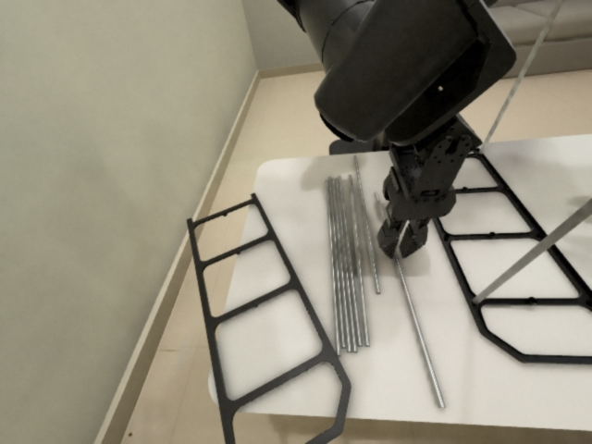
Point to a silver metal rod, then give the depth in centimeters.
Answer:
(329,181), 61.3 centimeters

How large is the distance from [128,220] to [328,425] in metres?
1.04

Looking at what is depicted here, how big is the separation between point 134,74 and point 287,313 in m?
1.17

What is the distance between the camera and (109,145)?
85.1cm

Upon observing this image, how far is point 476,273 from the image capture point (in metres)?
0.42

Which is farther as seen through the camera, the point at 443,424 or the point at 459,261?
the point at 443,424

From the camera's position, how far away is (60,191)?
0.69 m

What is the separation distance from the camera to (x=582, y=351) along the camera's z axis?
0.33 metres

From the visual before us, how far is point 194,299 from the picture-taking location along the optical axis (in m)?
1.13

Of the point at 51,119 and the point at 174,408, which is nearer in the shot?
the point at 51,119

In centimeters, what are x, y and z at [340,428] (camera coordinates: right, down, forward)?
(5.8, 26.7, 30.1)

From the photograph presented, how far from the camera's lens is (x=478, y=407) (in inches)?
12.05

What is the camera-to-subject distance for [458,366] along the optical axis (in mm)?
336

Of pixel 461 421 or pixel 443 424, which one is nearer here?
pixel 461 421

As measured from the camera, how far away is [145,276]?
0.99 metres

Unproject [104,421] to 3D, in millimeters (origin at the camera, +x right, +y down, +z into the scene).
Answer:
(-647, 672, 783)

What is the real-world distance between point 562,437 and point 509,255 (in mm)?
751

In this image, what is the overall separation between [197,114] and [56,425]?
4.883 feet
